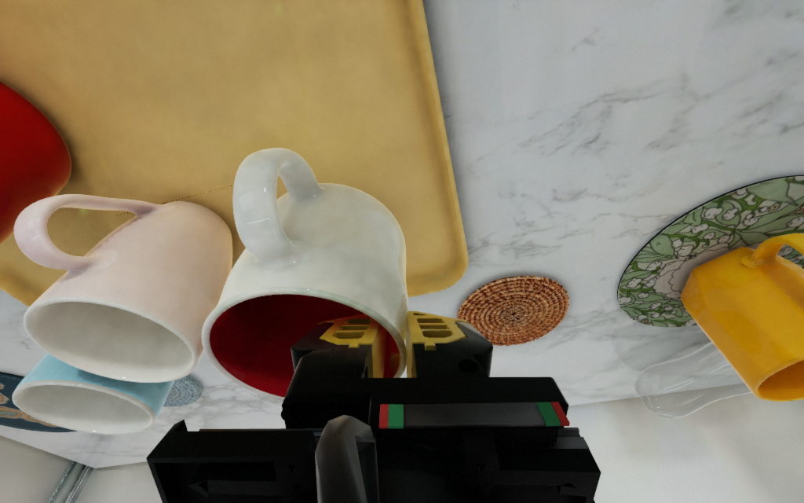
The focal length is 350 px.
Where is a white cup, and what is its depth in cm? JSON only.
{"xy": [294, 248], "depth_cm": 13.0}
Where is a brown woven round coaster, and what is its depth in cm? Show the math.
Location: (539, 299)
Edges: (458, 310), (566, 310)
Apparent size = 566 - 458 = 108 px
True size ≈ 10.8 cm
Depth = focal length · true size / apparent size = 350 · 10.8 / 108 = 35.0 cm
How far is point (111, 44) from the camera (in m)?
0.181
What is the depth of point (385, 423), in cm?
7.8
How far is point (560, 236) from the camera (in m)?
0.284
